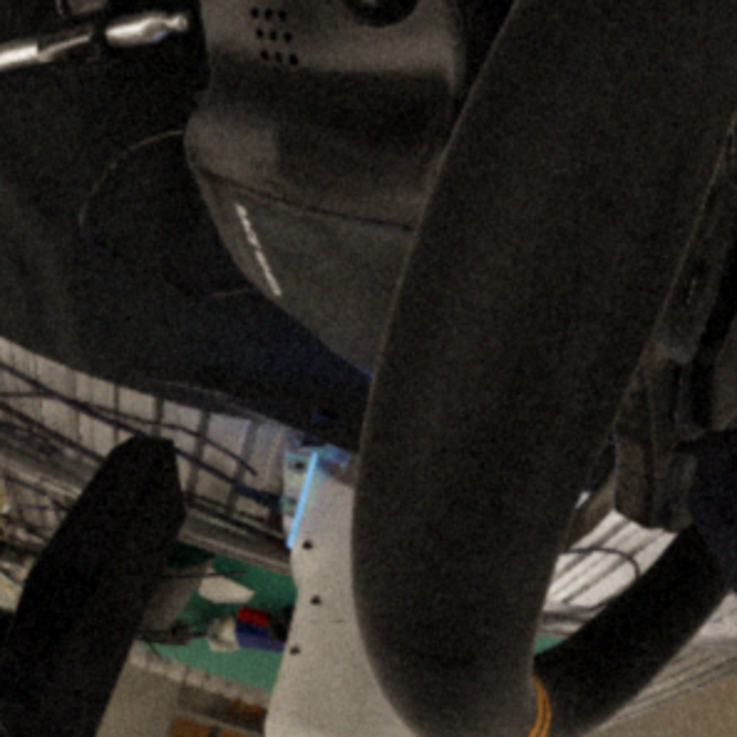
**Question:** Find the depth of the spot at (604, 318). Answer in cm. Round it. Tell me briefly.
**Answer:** Close to 7 cm.

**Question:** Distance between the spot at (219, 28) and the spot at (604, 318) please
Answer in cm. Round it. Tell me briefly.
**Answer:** Somewhere around 22 cm.

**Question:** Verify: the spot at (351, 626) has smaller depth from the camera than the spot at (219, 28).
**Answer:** No

